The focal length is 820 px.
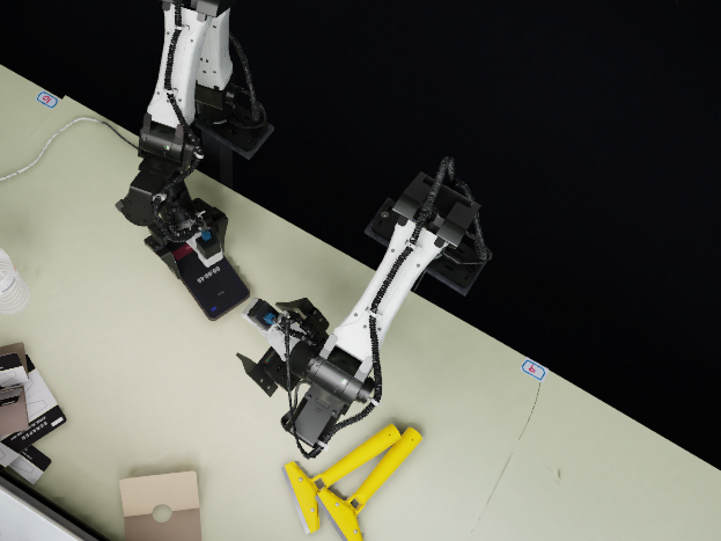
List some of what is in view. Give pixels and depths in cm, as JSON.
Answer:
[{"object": "packaging card", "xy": [49, 419], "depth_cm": 127.3}]

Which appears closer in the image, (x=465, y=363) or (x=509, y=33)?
(x=465, y=363)

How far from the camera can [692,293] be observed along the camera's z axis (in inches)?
93.22

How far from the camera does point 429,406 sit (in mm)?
1377

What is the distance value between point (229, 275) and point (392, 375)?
322mm

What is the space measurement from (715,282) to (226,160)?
1483 mm

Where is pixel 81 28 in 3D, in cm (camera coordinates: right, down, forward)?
(-84.9, -73.7, 242.0)

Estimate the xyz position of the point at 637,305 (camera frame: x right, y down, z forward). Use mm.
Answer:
(754, 93, 2331)

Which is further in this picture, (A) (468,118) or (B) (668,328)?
(A) (468,118)

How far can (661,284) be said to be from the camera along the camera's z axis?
2.365m

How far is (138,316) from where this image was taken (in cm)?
136.1

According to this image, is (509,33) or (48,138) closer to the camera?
(48,138)

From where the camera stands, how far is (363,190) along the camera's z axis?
2.346 metres

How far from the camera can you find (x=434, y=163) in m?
2.410

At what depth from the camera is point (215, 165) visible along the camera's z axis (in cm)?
165.2

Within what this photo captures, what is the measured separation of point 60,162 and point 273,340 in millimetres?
593

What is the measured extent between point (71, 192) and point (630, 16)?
2.016 metres

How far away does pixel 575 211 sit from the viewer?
2415 millimetres
